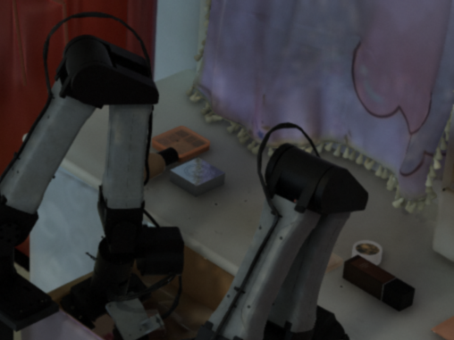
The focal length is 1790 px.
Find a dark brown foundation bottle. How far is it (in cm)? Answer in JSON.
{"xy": [358, 269], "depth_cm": 266.7}
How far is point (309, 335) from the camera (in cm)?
240.8
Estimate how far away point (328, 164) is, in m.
2.270
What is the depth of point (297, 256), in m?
2.358
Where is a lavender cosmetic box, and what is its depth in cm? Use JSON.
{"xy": [203, 177], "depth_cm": 289.0}
